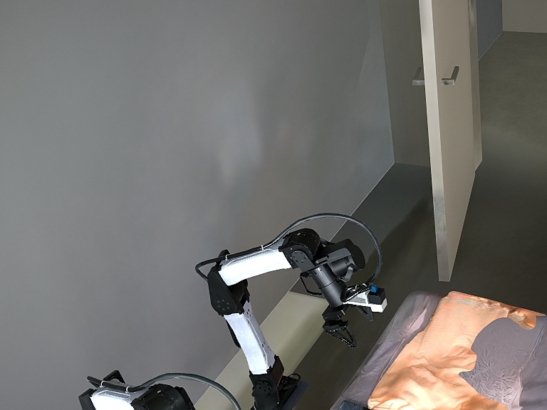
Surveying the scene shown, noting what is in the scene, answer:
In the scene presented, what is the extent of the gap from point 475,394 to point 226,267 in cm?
73.6

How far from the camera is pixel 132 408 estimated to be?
5.208 ft

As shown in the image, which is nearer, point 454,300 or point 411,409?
point 411,409

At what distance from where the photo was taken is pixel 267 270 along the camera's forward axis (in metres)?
1.986

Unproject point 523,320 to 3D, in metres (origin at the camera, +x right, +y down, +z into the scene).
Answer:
(0.692, 0.320, 2.421)

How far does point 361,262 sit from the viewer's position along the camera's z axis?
1926 millimetres

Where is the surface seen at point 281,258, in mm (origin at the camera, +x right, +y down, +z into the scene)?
(18, 119, 1944)

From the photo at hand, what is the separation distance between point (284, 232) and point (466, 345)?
0.722 m

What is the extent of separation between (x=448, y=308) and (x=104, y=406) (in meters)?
1.169

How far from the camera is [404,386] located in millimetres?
2270

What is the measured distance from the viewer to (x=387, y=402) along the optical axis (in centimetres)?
223.0

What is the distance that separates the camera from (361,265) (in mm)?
1921

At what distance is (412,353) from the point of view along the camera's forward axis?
93.74 inches

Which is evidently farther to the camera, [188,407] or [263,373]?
[263,373]

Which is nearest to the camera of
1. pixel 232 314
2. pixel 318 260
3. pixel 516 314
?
pixel 318 260

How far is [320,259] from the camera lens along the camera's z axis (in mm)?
1925

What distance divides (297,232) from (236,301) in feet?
0.770
